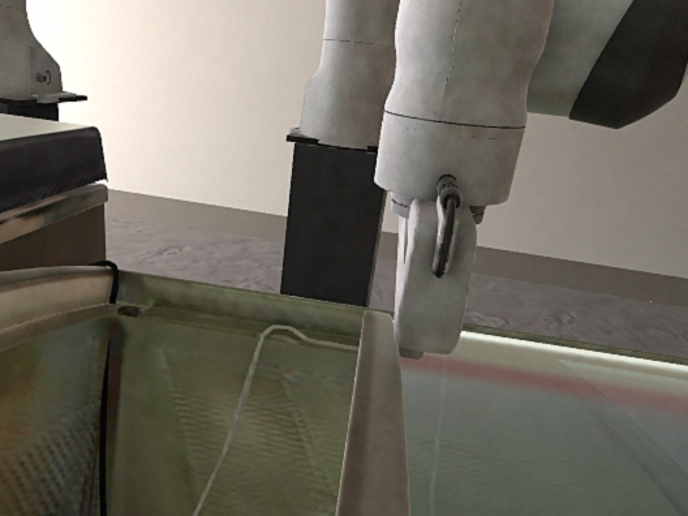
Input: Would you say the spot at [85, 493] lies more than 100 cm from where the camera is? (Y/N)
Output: N.
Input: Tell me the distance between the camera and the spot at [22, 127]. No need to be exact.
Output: 70 cm.
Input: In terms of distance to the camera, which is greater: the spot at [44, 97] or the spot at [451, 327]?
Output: The spot at [44, 97].
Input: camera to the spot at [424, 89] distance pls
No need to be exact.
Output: 35 cm.
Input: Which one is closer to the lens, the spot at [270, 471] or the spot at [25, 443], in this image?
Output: The spot at [25, 443].
